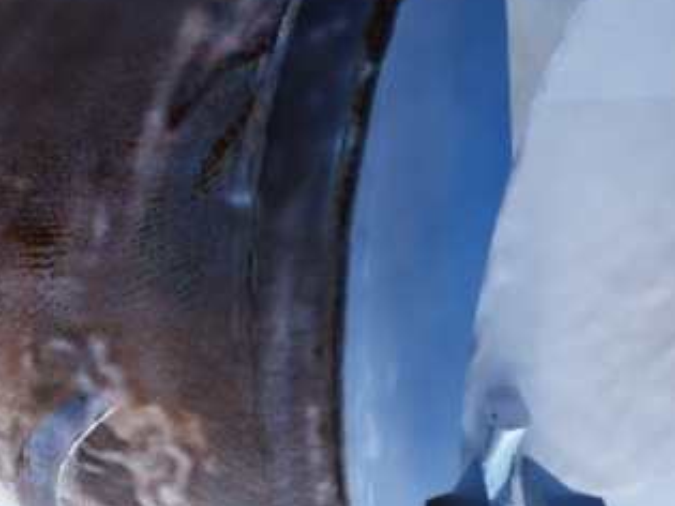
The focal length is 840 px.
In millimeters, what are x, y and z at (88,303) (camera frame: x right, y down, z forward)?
(-84, 16, 275)

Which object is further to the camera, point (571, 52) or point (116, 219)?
point (116, 219)

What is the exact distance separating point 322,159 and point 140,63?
0.089 metres

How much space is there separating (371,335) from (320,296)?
0.060 feet

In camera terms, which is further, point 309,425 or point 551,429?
point 309,425

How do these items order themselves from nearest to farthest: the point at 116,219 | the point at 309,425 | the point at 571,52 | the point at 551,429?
the point at 571,52
the point at 551,429
the point at 309,425
the point at 116,219

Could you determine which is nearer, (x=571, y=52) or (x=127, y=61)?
(x=571, y=52)

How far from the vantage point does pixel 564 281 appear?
0.572 feet

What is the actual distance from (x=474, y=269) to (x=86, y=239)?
13.1 centimetres

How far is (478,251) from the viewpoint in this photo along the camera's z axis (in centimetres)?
28.2

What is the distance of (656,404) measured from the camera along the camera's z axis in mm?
187

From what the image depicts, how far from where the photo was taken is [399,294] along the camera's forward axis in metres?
0.240

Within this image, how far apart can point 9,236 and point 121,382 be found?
0.246 ft

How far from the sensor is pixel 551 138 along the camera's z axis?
16.6 cm

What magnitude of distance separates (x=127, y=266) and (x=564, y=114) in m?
0.152

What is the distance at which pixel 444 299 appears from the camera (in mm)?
264

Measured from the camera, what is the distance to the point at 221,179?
237 millimetres

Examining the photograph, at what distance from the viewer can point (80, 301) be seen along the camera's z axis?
0.910 feet

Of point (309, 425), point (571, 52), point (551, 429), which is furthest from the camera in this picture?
point (309, 425)

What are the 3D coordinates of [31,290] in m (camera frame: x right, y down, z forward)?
(-0.113, 0.012, 0.293)

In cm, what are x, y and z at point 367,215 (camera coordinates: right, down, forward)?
(0.8, -1.0, 22.3)

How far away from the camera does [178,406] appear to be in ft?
0.845

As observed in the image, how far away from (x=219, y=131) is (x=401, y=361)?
0.282 ft
